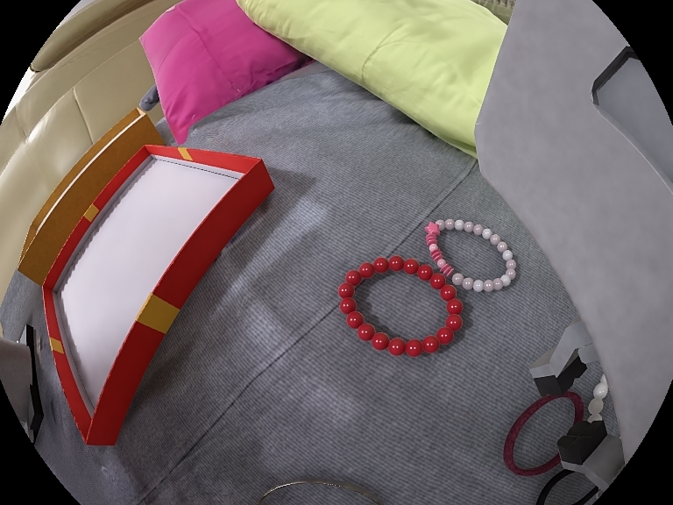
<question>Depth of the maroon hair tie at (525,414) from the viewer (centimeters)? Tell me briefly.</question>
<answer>The depth is 8.4 cm.</answer>
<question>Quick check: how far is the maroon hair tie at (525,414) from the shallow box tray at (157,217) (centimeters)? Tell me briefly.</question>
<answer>I'd say 33.6 cm.</answer>
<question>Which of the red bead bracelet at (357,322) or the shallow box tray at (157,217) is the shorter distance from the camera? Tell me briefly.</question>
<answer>It's the red bead bracelet.</answer>
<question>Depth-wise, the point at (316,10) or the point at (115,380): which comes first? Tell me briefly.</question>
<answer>The point at (115,380), I think.</answer>
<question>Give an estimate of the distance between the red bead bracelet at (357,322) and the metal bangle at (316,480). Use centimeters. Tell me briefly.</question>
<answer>Somewhere around 8.8 cm.</answer>
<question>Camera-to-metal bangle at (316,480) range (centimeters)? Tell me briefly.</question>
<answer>The depth is 8.4 cm.</answer>
